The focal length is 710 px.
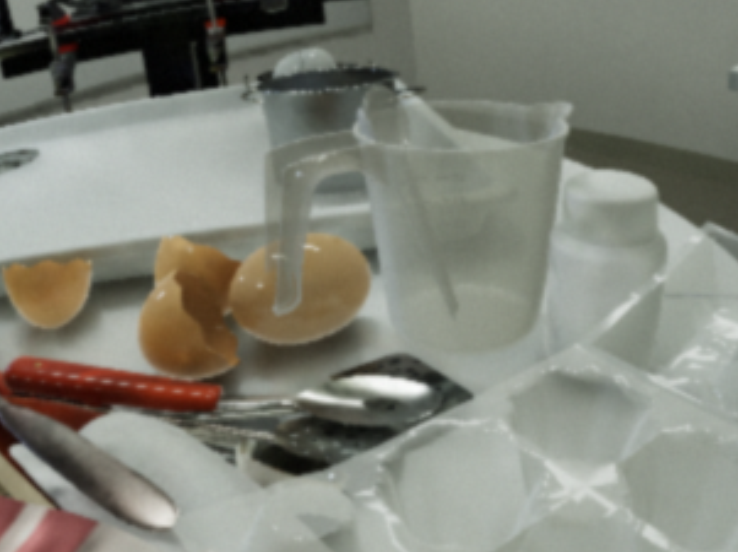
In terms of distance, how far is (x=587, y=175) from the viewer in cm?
25.8

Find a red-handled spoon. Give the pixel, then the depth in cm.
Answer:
(334, 401), 25.2 cm

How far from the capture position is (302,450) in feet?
0.718

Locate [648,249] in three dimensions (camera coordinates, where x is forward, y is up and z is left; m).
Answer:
(0.240, 0.011, -0.099)

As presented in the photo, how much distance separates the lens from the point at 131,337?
315 mm

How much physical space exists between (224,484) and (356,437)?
0.064 metres

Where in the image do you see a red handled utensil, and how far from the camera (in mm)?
(104,489), 179 mm

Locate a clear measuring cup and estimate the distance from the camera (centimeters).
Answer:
[440,212], 25.0 centimeters

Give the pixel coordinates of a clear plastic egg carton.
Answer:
(692, 494)

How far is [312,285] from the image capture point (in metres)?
0.276

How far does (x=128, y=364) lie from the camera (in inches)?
11.52

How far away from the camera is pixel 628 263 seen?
0.238 meters

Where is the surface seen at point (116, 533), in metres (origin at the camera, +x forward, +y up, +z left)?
(0.101, -0.041, 0.039)

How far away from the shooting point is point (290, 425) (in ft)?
0.779

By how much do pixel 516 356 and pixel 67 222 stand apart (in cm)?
32.9

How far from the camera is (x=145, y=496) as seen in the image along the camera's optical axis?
0.176 meters

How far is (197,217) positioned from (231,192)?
0.154 ft
